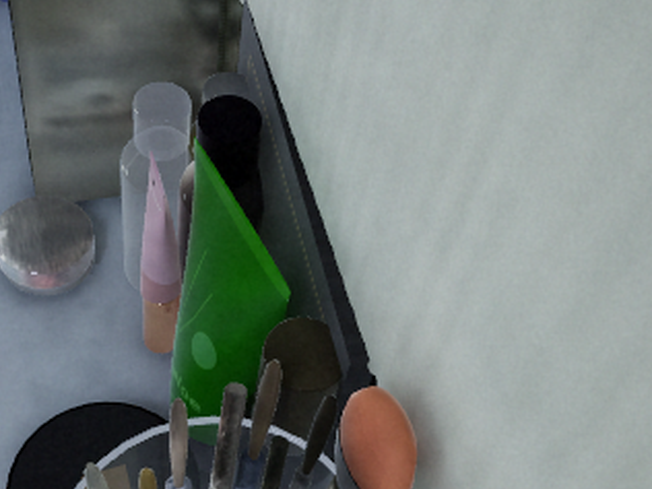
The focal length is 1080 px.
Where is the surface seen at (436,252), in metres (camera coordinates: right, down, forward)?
(0.028, 0.002, 0.272)

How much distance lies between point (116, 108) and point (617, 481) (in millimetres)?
367

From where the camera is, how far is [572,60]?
0.647 feet

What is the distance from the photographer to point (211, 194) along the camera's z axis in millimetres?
386

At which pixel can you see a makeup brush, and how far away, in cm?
(378, 479), 28.8 cm

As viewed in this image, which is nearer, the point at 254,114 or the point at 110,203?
the point at 254,114

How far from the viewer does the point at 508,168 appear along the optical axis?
0.745ft

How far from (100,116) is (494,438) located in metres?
0.322

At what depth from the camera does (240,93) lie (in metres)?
0.441

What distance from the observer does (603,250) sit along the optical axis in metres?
0.195

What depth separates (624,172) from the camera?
0.609 ft

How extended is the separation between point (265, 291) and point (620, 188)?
194 millimetres

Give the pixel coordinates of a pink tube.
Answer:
(157, 256)

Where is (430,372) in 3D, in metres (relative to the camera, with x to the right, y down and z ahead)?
(0.028, 0.034, 0.288)

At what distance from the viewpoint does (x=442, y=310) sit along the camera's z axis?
0.896 ft

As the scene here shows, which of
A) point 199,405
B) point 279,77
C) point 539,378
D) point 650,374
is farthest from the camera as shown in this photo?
point 199,405

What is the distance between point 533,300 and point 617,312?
0.031 metres

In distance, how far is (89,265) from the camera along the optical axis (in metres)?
0.526

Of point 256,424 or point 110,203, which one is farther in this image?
point 110,203
